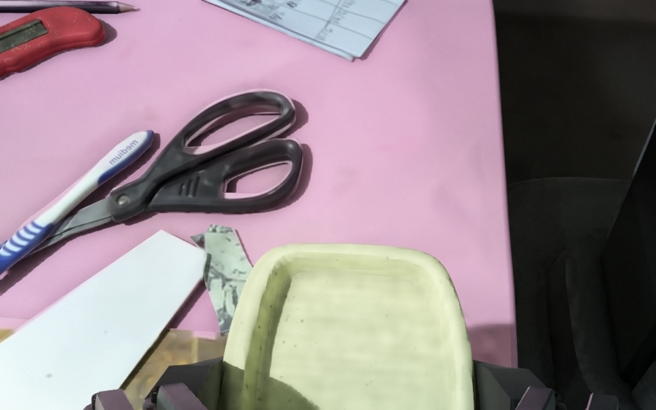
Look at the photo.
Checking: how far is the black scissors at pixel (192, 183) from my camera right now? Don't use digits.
three hundred seventy-six millimetres
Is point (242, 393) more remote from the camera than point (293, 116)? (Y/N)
N
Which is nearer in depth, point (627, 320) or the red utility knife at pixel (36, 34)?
the red utility knife at pixel (36, 34)
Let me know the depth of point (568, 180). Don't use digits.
nine hundred fifty-five millimetres
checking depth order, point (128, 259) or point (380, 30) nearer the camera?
point (128, 259)
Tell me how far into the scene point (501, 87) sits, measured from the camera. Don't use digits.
one thousand four hundred millimetres
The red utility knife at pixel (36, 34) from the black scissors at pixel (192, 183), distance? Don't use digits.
one hundred sixty-two millimetres
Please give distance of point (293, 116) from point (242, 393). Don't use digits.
two hundred twenty-seven millimetres
